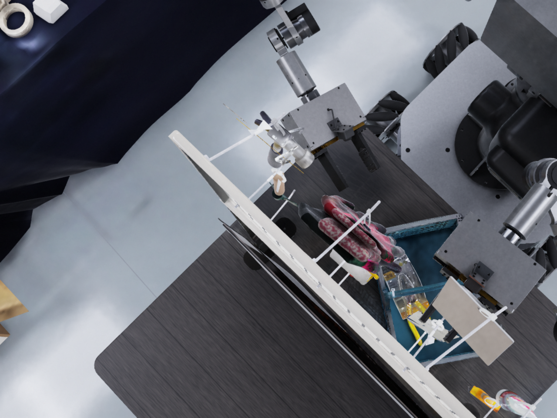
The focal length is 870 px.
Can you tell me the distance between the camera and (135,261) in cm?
275.0

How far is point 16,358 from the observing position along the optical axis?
2.728 m

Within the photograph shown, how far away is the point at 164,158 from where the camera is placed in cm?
280.0

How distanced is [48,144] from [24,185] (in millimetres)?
232

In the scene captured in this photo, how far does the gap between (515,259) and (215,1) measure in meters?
1.528

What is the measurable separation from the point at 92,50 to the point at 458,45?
1100mm

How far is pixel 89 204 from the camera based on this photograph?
2.794 metres

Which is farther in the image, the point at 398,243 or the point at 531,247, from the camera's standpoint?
the point at 531,247

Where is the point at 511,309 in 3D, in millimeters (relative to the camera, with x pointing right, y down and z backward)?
(344, 149, -1287)

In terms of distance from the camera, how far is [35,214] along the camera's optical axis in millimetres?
2803

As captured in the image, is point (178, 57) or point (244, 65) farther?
point (244, 65)

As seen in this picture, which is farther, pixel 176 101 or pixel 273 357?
pixel 176 101

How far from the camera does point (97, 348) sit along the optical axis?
271.3 centimetres

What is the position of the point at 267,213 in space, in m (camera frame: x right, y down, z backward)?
(-0.025, 0.010, -2.031)

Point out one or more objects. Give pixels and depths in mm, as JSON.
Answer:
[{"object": "small white block", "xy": [50, 12], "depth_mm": 2110}]

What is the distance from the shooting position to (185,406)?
1.970 m

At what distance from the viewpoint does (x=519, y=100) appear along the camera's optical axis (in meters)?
1.879

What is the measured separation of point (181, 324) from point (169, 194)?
84.5 centimetres
